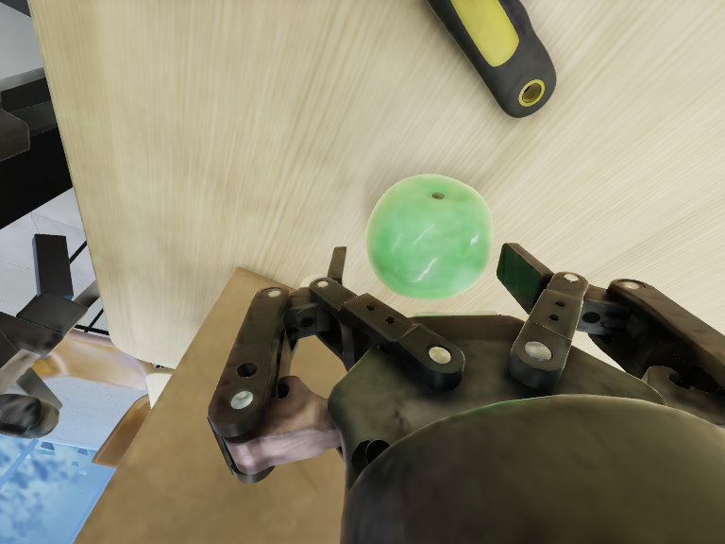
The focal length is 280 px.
If I drew a straight line from the green apple near (425, 235) to the adjustable wrench near (513, 64), how long would it be? Report lengths in m. Round it.
0.09 m
Where along the depth axis is the adjustable wrench near (513, 64), counting from the camera? Report lengths in m. Round it.
0.13 m
which is nearer, the surface at (374, 385) or the green apple near (425, 235)
the surface at (374, 385)
What's the distance to the surface at (467, 259) from the camera position? Report lengths in m. Round it.
0.14 m
Can you tell me whether the surface at (65, 102) or the surface at (380, 348) is closer to the camera?
the surface at (380, 348)
Does the surface at (718, 348) or the surface at (502, 55) sit farther from the camera?
the surface at (502, 55)
What's the straight distance from the surface at (502, 55) over to the surface at (241, 451)? Report lengths in m. Round it.
0.18 m
Quick one: depth of the surface at (241, 451)? Report lengths in m. Round it.
0.07 m
